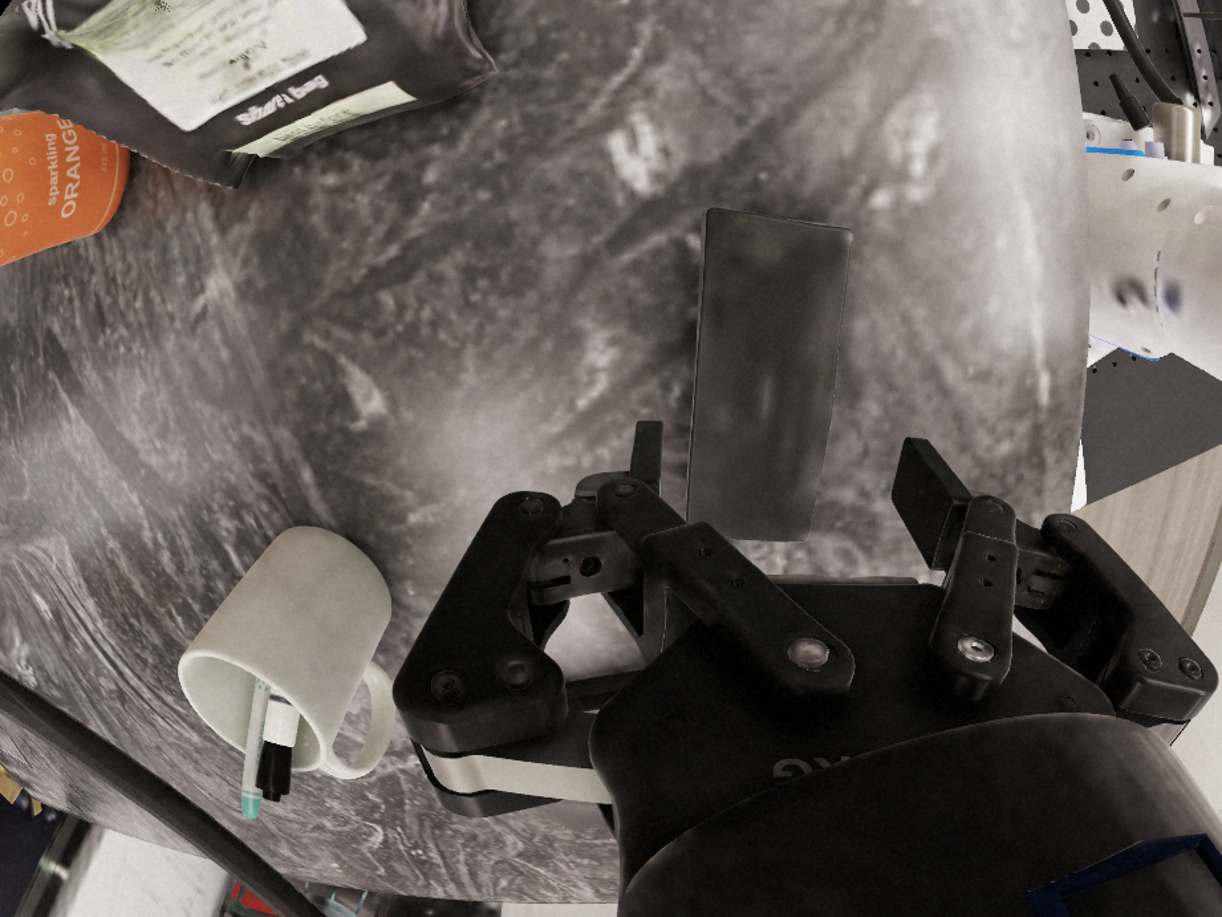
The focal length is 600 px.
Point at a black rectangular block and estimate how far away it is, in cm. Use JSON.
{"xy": [767, 402], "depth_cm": 20.5}
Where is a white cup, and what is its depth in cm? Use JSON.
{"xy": [332, 597], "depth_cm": 23.7}
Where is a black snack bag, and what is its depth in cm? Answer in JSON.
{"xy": [385, 28], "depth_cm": 10.9}
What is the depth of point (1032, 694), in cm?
8.0
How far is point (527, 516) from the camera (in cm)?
11.0
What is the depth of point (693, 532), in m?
0.100
